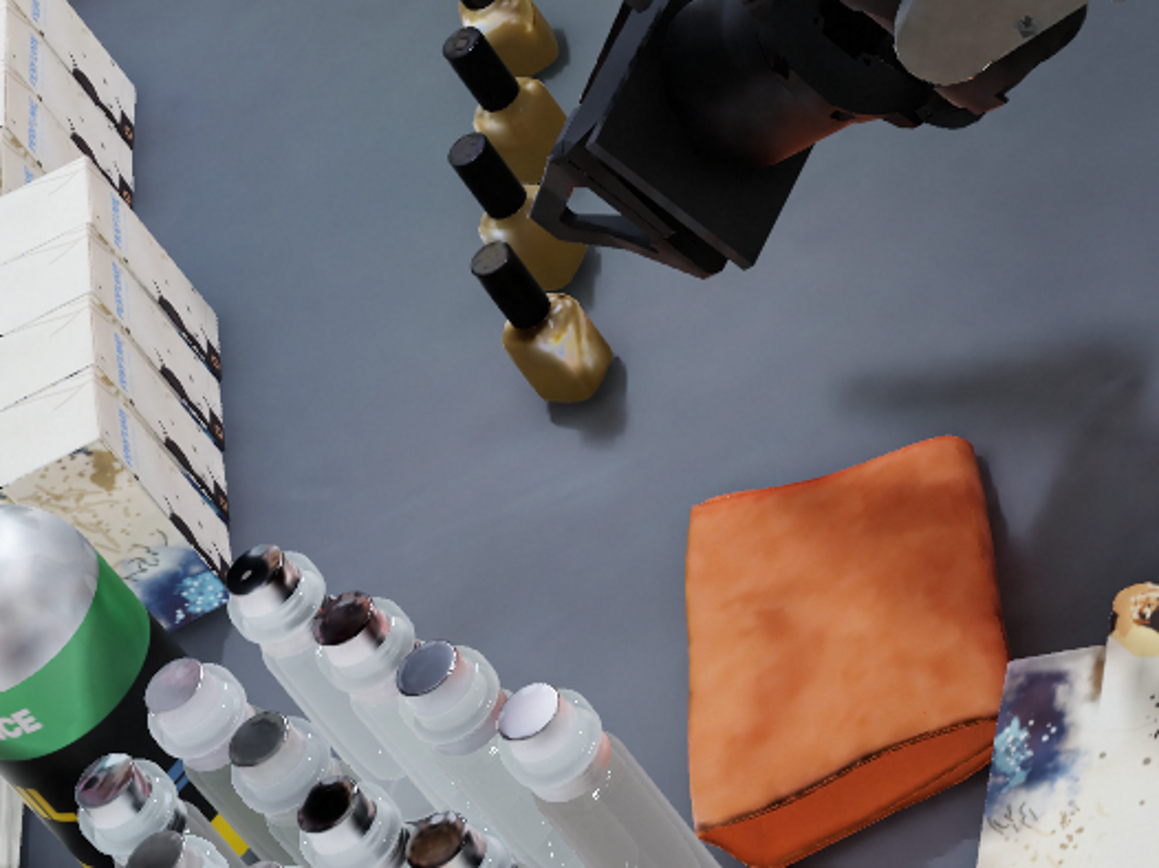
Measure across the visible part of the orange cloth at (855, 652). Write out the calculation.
Actual size ≈ 10.3 cm
Edge pixels: (690, 680), (1004, 628)
Size in pixels = √((1004 − 690)² + (680 − 628)²) = 318 px
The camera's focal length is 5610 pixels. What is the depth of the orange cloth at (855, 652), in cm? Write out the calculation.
Distance from the camera = focal length × actual size ÷ size in pixels = 5610 × 10.3 ÷ 318 = 181.7 cm
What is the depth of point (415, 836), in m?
1.645
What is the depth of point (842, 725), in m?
1.716
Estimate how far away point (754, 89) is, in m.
1.703
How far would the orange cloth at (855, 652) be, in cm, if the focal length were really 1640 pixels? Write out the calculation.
Distance from the camera = focal length × actual size ÷ size in pixels = 1640 × 10.3 ÷ 318 = 53.1 cm
